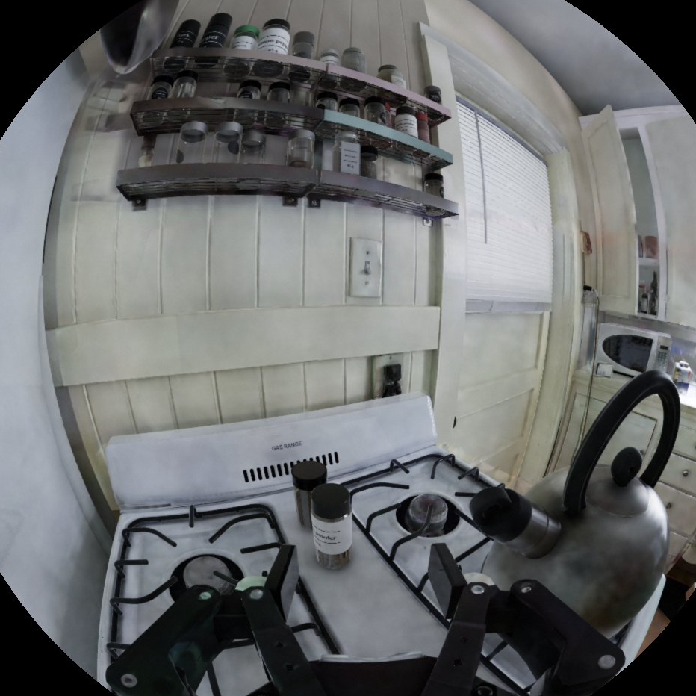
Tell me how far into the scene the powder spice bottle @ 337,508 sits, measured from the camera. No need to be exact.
10 in
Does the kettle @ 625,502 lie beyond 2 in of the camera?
yes
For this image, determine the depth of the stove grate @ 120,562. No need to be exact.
7 in
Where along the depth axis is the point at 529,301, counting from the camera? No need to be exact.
39 in
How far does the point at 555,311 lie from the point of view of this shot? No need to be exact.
44 in
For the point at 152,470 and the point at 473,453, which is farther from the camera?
the point at 473,453
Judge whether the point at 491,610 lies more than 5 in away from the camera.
no
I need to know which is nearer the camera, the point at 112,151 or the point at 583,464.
the point at 583,464
